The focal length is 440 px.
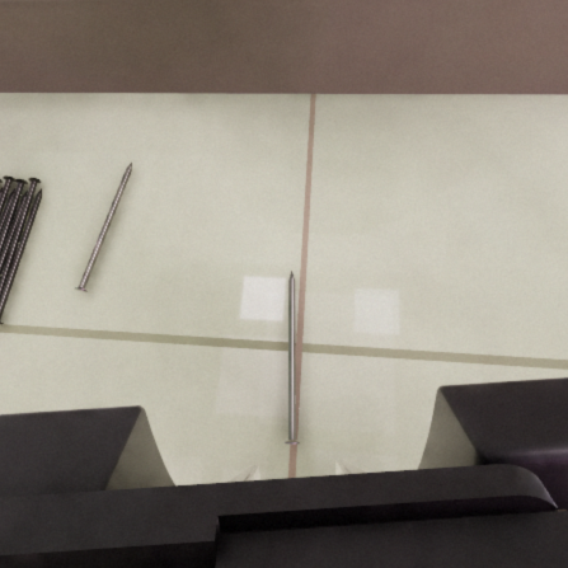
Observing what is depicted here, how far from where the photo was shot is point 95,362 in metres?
0.21

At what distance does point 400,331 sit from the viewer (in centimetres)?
20.6

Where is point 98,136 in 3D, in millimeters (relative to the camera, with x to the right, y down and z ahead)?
(-109, -90, 246)

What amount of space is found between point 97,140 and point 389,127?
0.550ft

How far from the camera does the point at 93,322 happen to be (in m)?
0.22

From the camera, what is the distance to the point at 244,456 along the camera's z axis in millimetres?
200

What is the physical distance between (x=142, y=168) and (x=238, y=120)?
60mm

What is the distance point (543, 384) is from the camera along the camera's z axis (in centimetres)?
5.2

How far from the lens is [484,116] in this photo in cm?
22.8

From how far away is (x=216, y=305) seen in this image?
0.708 feet

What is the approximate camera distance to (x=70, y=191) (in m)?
0.24

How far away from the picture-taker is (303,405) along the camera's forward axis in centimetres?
20.2

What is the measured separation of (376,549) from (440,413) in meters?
0.02

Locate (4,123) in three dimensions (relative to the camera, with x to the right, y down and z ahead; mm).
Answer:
(-170, -101, 254)

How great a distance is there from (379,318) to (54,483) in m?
0.18

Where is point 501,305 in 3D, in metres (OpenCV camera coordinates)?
(0.099, 0.005, 0.204)
